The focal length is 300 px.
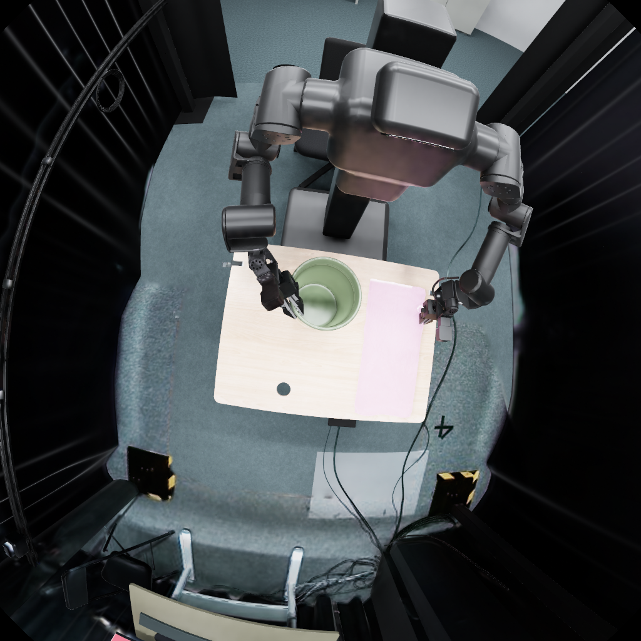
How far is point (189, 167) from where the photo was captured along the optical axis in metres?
1.70

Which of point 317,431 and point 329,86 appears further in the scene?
point 317,431

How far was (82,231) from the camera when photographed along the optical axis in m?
0.98

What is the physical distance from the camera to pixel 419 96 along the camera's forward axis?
29.4cm

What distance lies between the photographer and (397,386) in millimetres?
1053

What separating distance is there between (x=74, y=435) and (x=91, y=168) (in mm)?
1328

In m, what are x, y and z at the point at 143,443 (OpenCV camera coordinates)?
(-1.117, 0.774, 1.523)

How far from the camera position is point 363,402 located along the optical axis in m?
1.04

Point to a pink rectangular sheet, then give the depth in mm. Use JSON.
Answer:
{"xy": [397, 384], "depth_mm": 1054}

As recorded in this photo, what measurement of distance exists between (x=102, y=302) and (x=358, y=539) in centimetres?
213.0

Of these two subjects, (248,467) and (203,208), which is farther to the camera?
(203,208)

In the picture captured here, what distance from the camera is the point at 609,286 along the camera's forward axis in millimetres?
980

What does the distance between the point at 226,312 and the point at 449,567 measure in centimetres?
185.7

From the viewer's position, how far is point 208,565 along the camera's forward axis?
4.825 ft

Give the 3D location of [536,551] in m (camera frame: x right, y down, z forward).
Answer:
(1.189, 1.272, 0.956)

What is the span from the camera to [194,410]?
157.6cm

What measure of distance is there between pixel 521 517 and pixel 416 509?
71.4 centimetres
